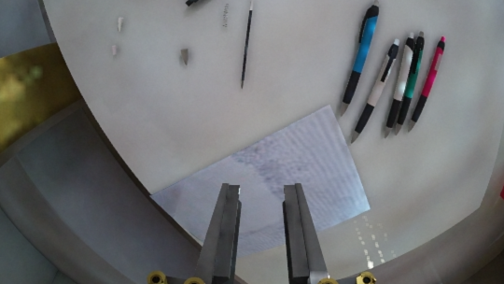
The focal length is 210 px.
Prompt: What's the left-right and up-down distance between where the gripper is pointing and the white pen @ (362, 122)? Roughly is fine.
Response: Right 5 inches; up 0 inches

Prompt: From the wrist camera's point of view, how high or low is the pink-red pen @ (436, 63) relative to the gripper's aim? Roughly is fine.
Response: Up 4 inches

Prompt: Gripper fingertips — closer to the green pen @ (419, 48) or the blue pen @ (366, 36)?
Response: The blue pen

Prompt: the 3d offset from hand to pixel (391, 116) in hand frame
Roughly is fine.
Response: Right 6 inches; up 1 inch; forward 4 inches

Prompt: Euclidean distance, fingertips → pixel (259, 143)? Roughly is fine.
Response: 4 inches

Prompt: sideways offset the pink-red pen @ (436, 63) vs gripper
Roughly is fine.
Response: Right 9 inches

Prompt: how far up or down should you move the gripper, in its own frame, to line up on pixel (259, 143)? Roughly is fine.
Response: Down 1 inch

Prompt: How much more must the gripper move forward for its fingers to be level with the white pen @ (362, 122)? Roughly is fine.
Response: 4 inches

